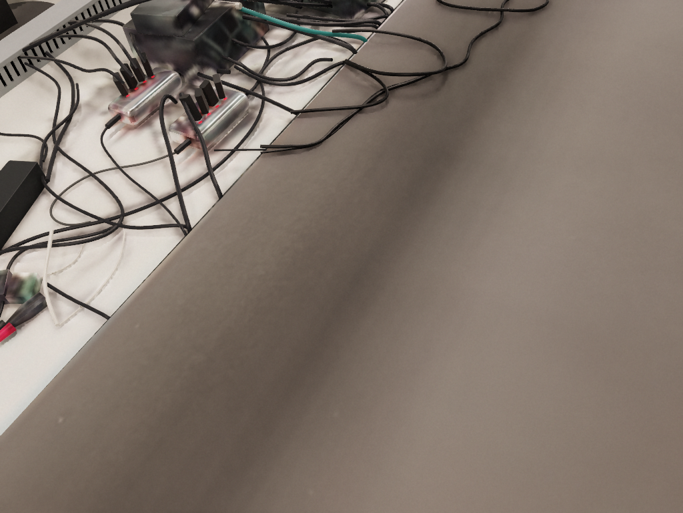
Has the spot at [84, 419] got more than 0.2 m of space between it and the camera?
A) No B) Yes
B
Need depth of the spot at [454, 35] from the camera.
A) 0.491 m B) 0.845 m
B
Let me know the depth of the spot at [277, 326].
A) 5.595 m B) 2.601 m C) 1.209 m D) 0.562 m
D
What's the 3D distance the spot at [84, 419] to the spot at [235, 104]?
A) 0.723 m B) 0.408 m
B
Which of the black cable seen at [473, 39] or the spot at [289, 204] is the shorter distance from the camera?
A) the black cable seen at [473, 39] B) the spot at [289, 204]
B
